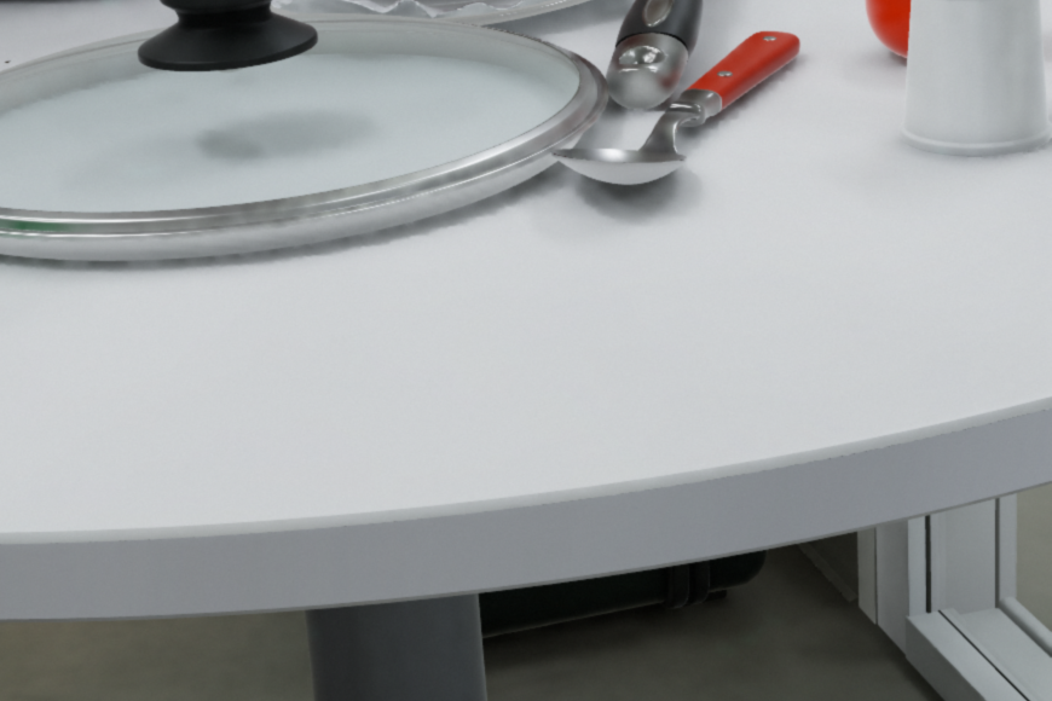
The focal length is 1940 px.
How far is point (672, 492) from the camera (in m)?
0.39
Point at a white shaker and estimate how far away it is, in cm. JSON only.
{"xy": [993, 46], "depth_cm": 56.1}
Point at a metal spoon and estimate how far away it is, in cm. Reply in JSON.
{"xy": [730, 80], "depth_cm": 63.7}
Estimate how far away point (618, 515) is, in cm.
38.9
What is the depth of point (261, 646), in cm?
169.0
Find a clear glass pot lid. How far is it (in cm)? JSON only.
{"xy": [1, 155], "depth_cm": 57.8}
